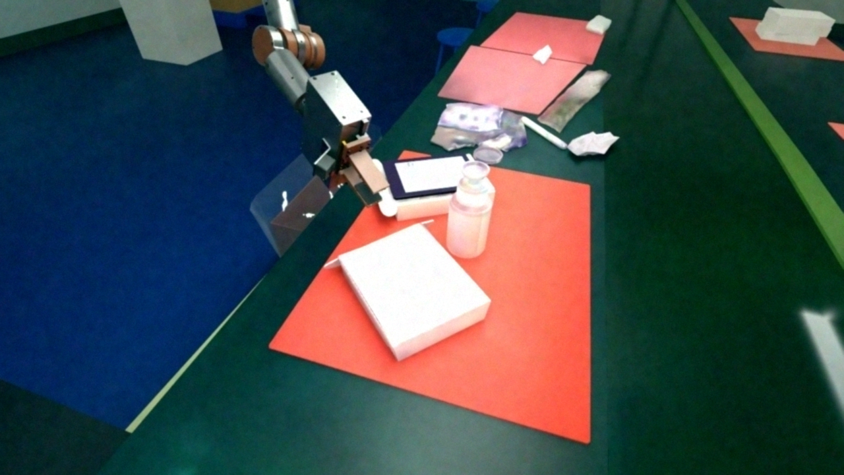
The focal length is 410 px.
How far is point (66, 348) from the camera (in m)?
1.332
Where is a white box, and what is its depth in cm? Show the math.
Location: (399, 300)
Endpoints: (369, 317), (452, 257)
Size in the image = √((452 - 369)² + (317 - 257)²) = 102 px
Actual size ≈ 13.7 cm
Distance = focal length × actual size / size in the image = 410 × 13.7 / 102 = 55.1 cm
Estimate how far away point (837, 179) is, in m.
0.809
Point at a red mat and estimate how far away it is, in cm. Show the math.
Location: (562, 45)
Endpoints: (499, 28), (600, 44)
Size in the image = √((600 - 499)² + (44 - 28)²) = 102 px
Actual size ≈ 37.5 cm
Distance = focal length × actual size / size in the image = 410 × 37.5 / 102 = 150.7 cm
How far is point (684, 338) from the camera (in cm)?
51.5
